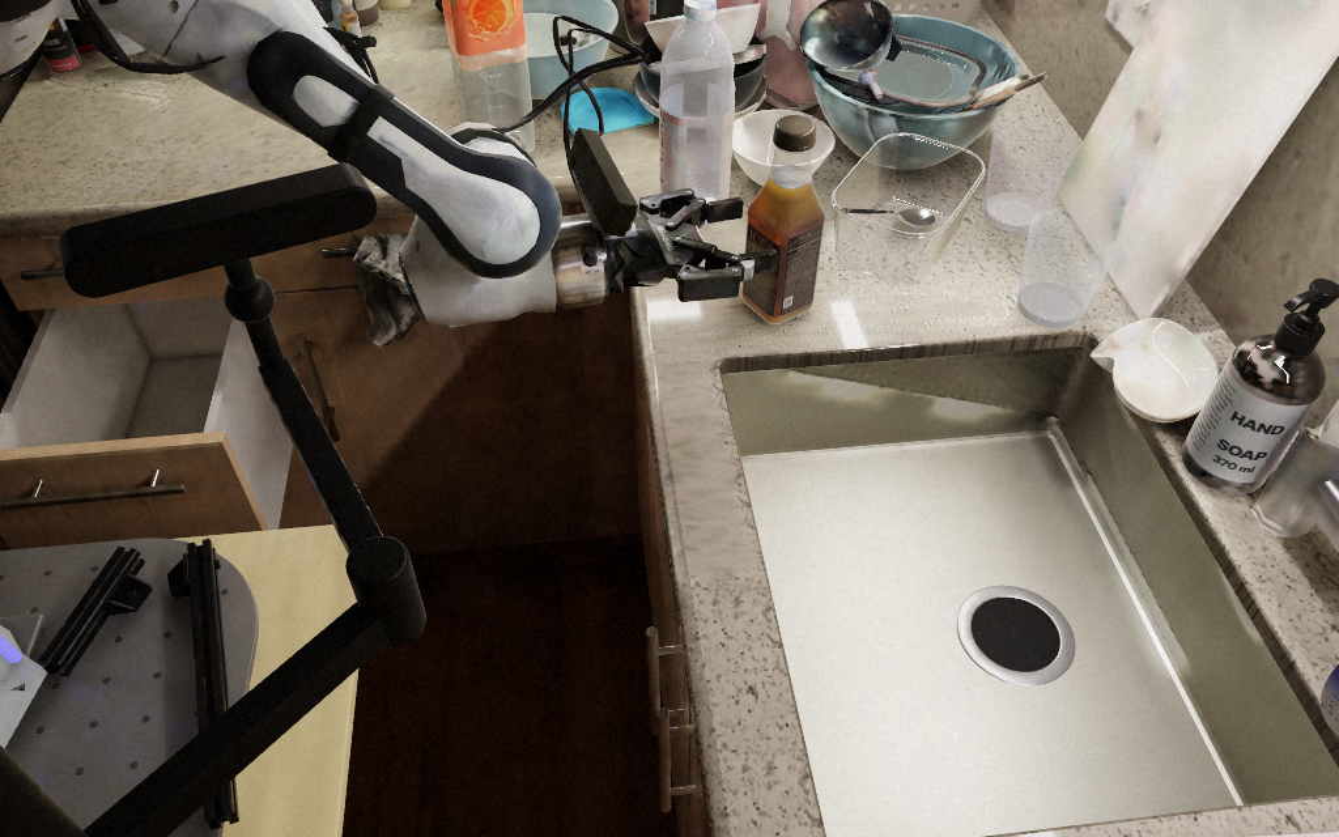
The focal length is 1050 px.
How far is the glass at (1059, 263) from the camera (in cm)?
106.7
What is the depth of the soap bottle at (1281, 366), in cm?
92.8
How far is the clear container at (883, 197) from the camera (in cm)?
117.0
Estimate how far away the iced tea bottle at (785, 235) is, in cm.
103.6
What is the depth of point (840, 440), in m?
1.18
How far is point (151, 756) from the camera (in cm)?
82.1
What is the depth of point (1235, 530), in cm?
92.1
